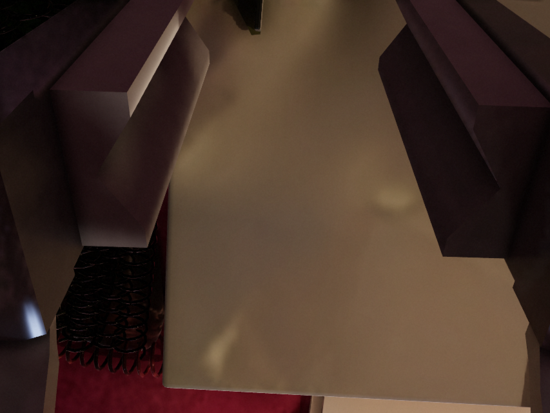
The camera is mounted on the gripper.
L/R of the loose spiral coil near (138, 277) w.r.t. gripper = left
the point at (476, 385) sideways distance from gripper (cm; use signs: + is left) = -6.4
TCP to the loose spiral coil near (138, 277) along tool axis (cm) = 5.7
